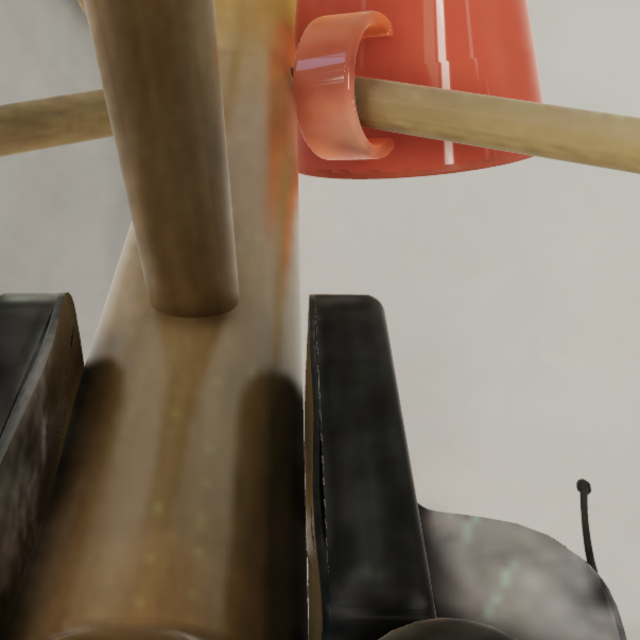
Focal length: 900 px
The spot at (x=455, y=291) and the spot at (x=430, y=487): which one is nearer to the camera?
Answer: Going with the spot at (x=455, y=291).
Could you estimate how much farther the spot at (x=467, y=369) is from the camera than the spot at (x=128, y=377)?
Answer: 0.402 m.
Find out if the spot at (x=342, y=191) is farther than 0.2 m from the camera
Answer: Yes
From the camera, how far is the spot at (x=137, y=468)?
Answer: The spot at (x=137, y=468) sits about 0.067 m away.
